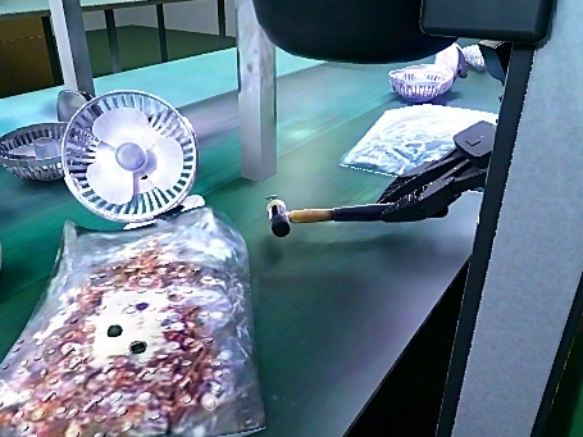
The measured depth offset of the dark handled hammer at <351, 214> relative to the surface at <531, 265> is 0.234 m.
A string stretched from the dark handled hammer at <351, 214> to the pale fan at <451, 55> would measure 0.802 m.
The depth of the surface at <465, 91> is 1.399 m.
